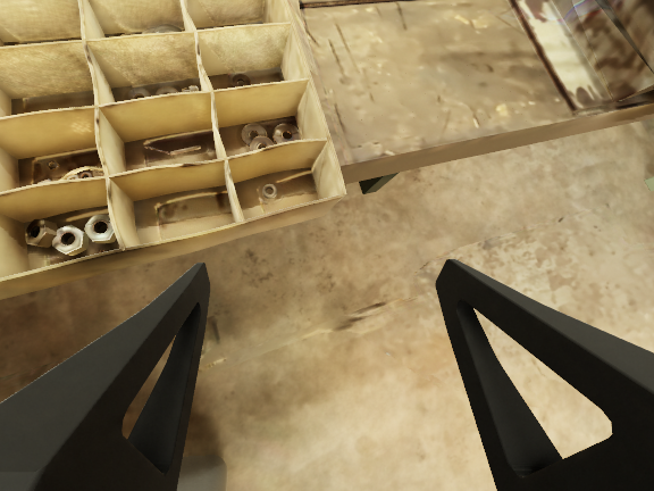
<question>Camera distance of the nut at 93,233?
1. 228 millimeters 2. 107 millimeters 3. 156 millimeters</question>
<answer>3</answer>
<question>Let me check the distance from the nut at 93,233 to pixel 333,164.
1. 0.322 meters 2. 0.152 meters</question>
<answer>2</answer>
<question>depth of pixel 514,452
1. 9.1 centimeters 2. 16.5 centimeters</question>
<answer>1</answer>
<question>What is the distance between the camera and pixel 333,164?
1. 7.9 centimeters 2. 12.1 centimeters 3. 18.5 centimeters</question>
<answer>3</answer>
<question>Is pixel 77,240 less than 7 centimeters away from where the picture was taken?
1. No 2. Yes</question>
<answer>1</answer>
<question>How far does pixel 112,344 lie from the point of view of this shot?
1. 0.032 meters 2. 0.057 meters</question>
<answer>2</answer>
